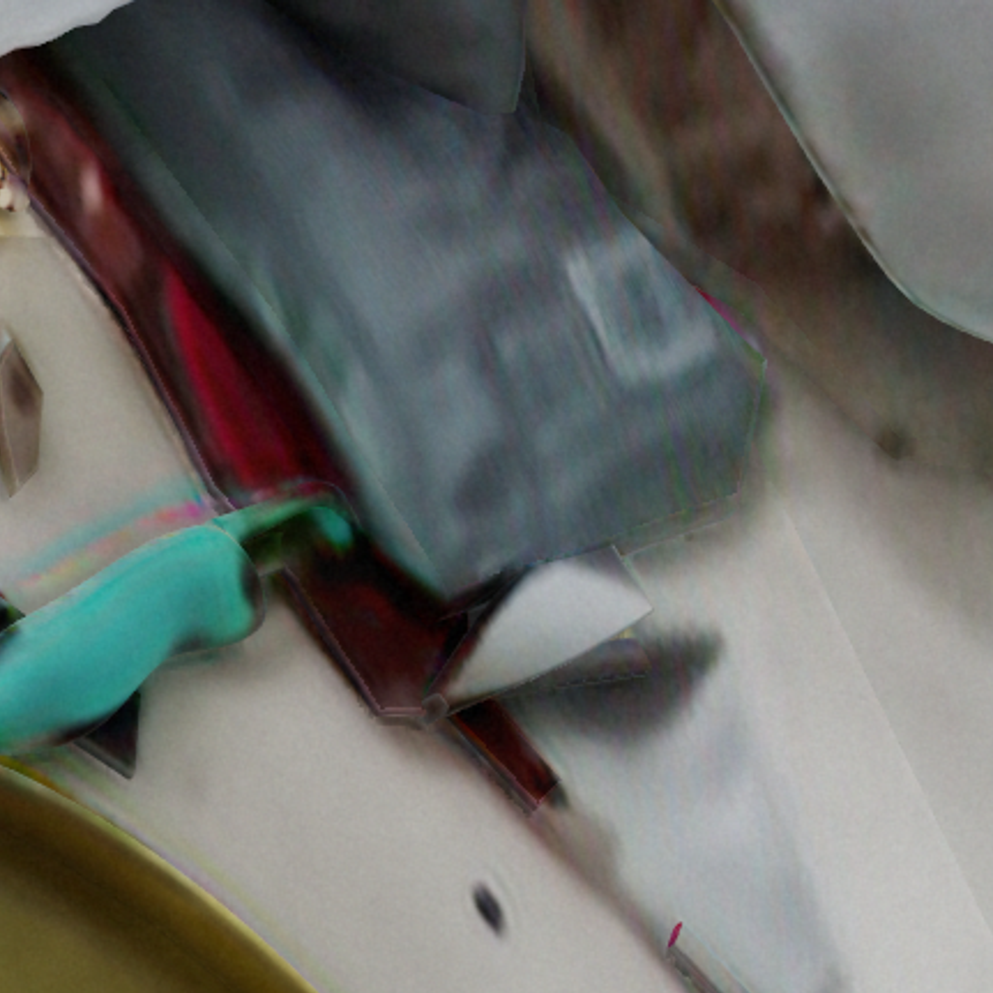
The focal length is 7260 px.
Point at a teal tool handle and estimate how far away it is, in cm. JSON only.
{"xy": [88, 650], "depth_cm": 144.6}
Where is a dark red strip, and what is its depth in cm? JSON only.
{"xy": [254, 436], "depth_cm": 154.7}
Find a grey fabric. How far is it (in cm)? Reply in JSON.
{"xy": [434, 261], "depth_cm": 161.4}
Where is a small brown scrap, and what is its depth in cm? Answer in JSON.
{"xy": [8, 392], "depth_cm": 148.5}
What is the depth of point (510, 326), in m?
1.627
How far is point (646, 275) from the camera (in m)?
1.692
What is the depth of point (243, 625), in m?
1.500
